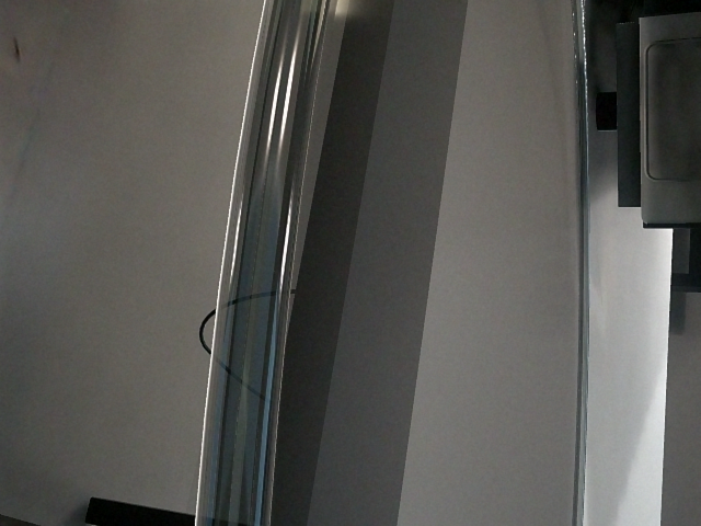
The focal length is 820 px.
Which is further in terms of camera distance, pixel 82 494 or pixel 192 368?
pixel 192 368

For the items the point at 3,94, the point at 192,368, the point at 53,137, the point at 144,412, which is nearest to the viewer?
the point at 3,94

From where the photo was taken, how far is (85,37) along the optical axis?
1147 millimetres

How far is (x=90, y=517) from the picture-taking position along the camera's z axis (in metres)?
1.16

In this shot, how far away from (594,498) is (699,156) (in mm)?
215

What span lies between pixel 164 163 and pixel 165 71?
0.15 metres

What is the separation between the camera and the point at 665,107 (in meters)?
0.38

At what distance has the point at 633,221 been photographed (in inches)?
25.30

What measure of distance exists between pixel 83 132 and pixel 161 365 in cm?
39.0

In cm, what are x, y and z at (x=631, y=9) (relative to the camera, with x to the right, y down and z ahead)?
(21.0, -18.9, 61.0)

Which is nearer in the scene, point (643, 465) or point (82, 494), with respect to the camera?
point (643, 465)

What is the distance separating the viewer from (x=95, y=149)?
1.17m

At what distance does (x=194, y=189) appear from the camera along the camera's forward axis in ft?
4.53

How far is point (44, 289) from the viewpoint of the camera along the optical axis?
1.08m

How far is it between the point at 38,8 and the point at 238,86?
1.549ft

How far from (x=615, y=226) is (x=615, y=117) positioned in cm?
10.7

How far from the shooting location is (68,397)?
1.13 meters

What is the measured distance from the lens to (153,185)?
4.214 ft

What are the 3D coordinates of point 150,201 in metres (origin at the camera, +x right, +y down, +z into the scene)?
(-0.313, -0.097, 1.278)

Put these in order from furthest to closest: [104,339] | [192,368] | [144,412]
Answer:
[192,368], [144,412], [104,339]

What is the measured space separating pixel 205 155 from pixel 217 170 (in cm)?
4.3

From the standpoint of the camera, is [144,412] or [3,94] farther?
[144,412]

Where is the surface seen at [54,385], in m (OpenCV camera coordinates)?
(-0.400, 0.165, 1.103)
